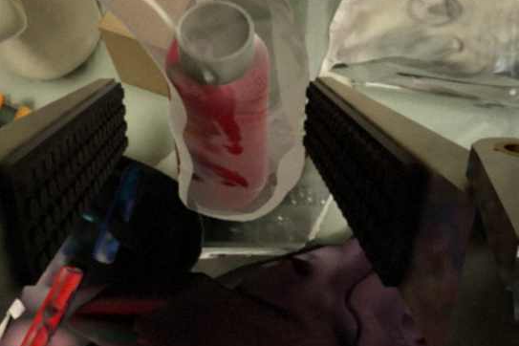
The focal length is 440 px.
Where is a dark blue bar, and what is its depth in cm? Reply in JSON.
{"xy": [127, 186], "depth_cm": 22.4}
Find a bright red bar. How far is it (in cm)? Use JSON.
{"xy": [59, 290], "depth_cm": 23.0}
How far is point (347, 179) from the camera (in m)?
0.086
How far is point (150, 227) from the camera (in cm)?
25.2
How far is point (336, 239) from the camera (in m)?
0.276
